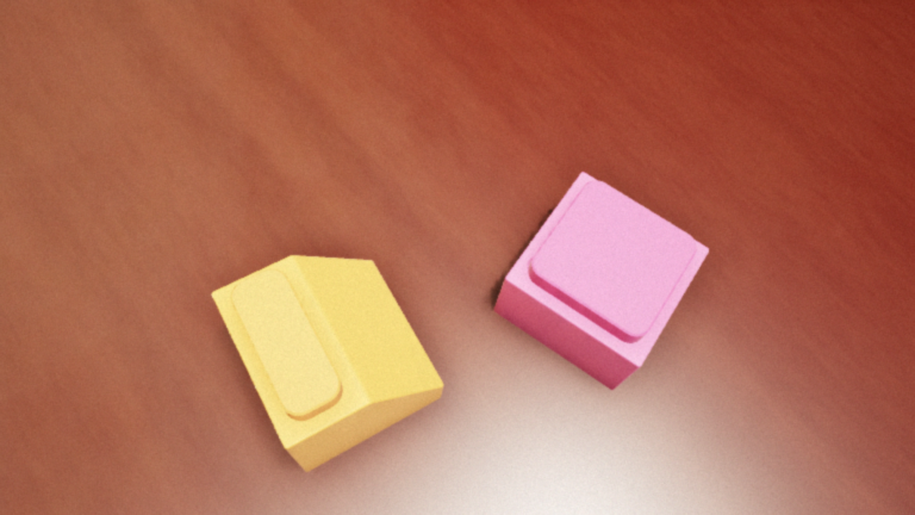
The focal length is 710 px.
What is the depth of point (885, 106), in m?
0.193
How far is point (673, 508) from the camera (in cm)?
14.5
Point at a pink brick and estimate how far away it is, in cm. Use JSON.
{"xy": [628, 254], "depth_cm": 14.1}
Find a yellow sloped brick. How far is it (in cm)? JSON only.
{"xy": [332, 389], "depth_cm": 11.6}
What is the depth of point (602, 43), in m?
0.194
